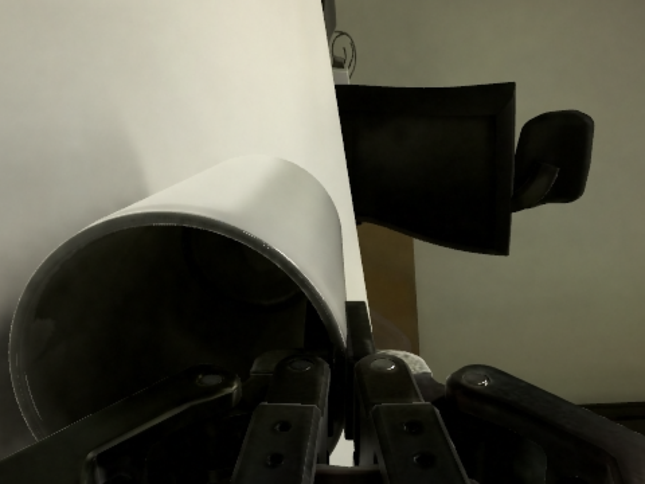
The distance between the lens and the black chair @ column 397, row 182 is 1359 millimeters.
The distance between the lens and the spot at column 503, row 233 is 1376 millimeters.
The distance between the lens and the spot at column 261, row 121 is 473 millimeters.
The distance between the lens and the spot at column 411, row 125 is 1254 millimeters.
